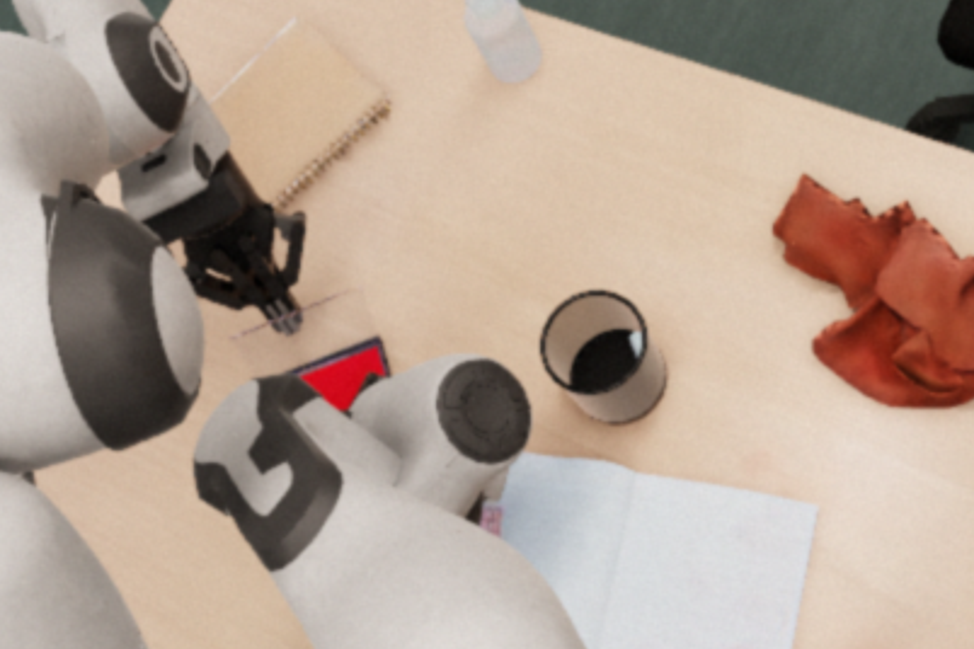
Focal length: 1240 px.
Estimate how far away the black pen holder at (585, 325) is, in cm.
96.3
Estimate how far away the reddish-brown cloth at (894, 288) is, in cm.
97.6
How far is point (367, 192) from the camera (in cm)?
117.8
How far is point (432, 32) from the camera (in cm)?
120.8
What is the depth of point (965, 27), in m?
1.338
